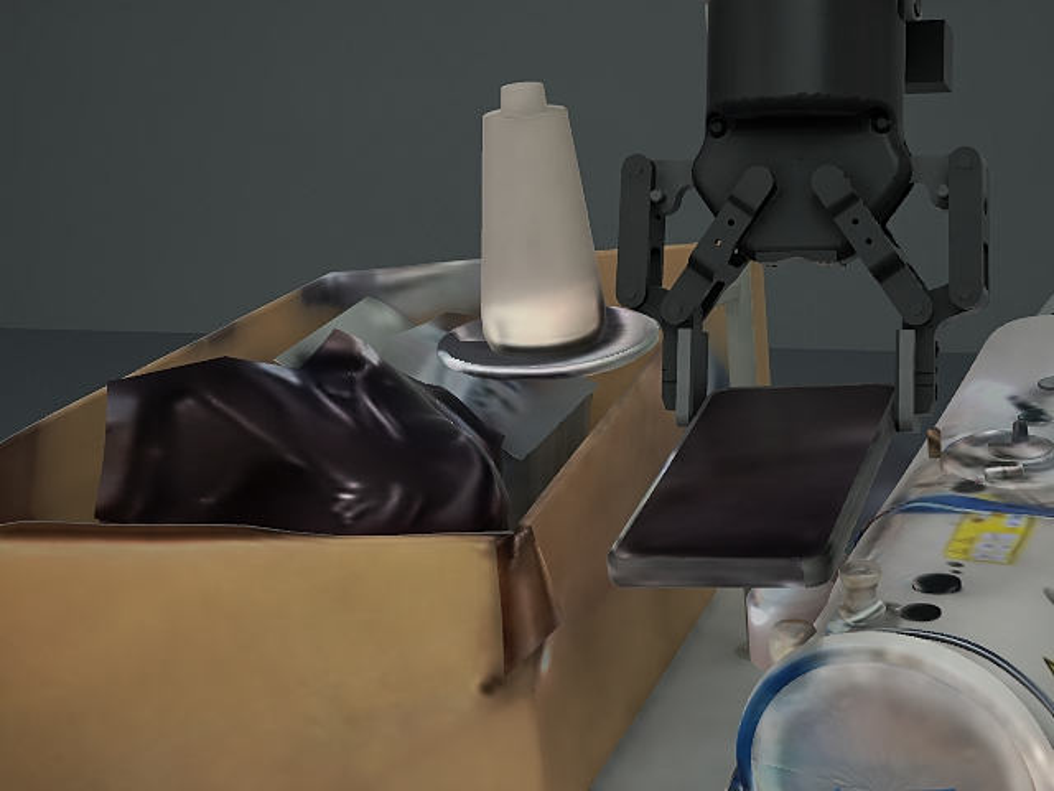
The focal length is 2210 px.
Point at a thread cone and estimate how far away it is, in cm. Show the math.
Position in the image: (547, 307)
Endpoints: (543, 88), (543, 357)
Apparent size = 357 - 88 = 269 px
Real size ≈ 13.9 cm
Depth = focal length × real size / apparent size = 2210 × 13.9 / 269 = 114.2 cm
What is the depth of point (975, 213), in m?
0.808
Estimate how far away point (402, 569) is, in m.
1.103
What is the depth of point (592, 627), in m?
1.205
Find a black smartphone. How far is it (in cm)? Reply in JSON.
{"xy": [717, 508], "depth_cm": 75.7}
